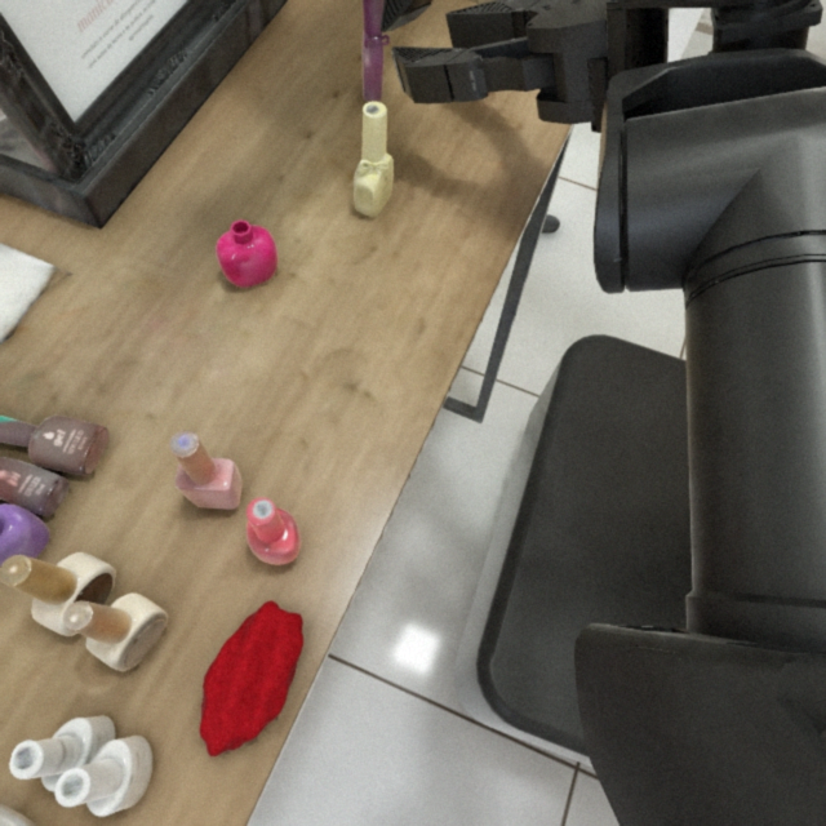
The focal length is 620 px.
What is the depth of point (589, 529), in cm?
81.3
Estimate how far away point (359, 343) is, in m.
0.430
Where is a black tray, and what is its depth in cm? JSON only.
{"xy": [176, 114], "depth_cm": 48.8}
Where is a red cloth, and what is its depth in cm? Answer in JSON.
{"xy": [243, 679], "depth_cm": 31.3}
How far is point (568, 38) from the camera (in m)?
0.342
